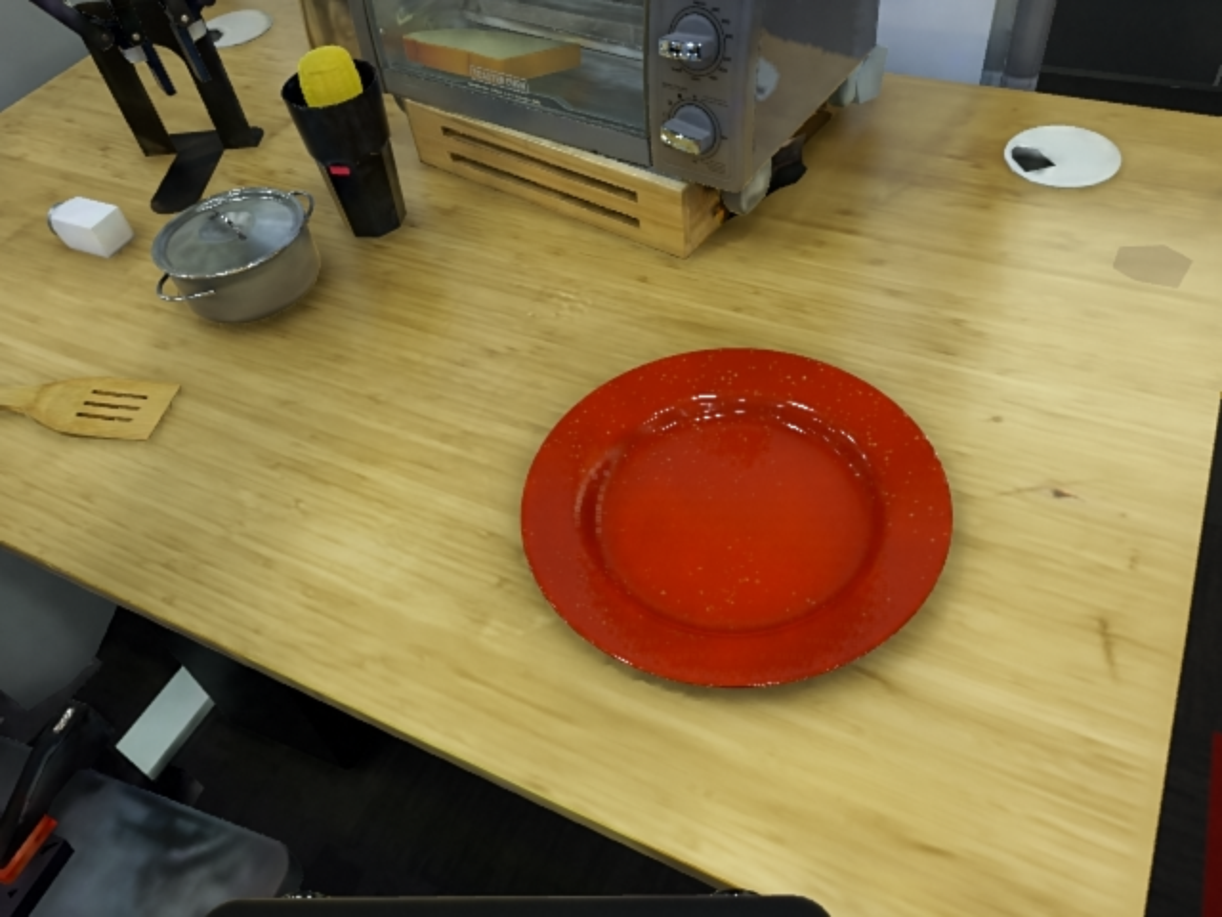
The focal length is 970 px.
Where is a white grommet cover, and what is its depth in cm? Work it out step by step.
Position in the image: (1095, 153)
Opposite edges: (1004, 157), (1120, 157)
Apparent span = 1120 − 1004 = 116 px
Real span ≈ 9.1 cm
Distance from the camera = focal length × real span / apparent span = 970 × 9.1 / 116 = 76.1 cm
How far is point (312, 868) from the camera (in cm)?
132.4
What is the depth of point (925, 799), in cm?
47.9
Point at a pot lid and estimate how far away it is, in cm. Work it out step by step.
Position in the image: (235, 224)
Opposite edges: (152, 258), (303, 208)
Apparent span = √((303 − 152)² + (258 − 208)²) = 159 px
Real span ≈ 12.0 cm
Distance from the camera = focal length × real span / apparent span = 970 × 12.0 / 159 = 73.2 cm
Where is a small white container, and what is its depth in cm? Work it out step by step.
Position in the image: (84, 230)
Opposite edges: (85, 251), (97, 202)
Apparent span = √((97 − 85)² + (251 − 202)²) = 50 px
Real span ≈ 4.5 cm
Distance from the camera = focal length × real span / apparent span = 970 × 4.5 / 50 = 87.3 cm
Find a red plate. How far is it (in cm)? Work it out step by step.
Position in the image: (695, 522)
Opposite edges: (521, 517), (952, 517)
Apparent span = 952 − 521 = 431 px
Real span ≈ 25.5 cm
Distance from the camera = focal length × real span / apparent span = 970 × 25.5 / 431 = 57.4 cm
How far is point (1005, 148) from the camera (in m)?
0.83
